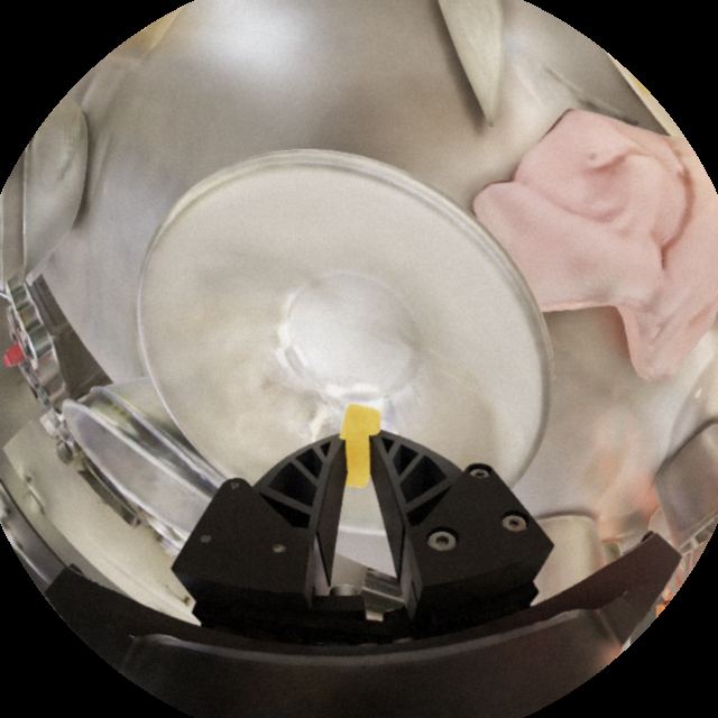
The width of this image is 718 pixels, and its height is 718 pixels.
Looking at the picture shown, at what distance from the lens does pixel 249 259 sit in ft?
0.380

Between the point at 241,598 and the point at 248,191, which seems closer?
the point at 241,598

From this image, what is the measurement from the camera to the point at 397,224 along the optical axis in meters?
0.086

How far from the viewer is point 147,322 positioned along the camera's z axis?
95 millimetres

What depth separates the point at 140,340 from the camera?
3.80 inches

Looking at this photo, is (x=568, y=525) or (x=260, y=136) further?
(x=568, y=525)

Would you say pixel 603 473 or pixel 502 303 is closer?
pixel 502 303

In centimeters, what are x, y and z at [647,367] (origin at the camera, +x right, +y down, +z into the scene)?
(14.6, 0.4, 8.2)

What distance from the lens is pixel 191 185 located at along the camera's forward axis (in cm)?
12.1

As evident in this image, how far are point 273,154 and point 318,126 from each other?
0.246ft

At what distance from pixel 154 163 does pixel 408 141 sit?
171mm

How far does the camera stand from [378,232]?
0.323 ft

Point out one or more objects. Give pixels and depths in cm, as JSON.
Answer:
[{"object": "steel bowl", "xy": [153, 489], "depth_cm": 23.4}, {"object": "long knife", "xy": [478, 75], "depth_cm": 5.9}]

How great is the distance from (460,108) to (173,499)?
422mm

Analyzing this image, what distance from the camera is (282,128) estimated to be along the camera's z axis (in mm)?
97

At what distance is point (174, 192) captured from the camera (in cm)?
12.5

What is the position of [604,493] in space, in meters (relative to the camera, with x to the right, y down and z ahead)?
(0.234, 0.128, 0.161)

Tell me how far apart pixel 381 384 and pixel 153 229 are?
7.75 inches
